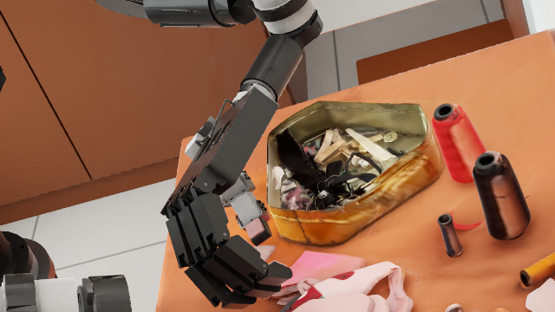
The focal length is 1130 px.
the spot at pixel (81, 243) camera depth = 3.0 meters
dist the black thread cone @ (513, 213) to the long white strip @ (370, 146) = 0.3 meters
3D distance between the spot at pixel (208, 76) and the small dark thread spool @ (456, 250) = 1.6 meters
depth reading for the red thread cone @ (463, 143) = 1.4 meters
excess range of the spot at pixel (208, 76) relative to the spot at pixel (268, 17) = 1.5 meters
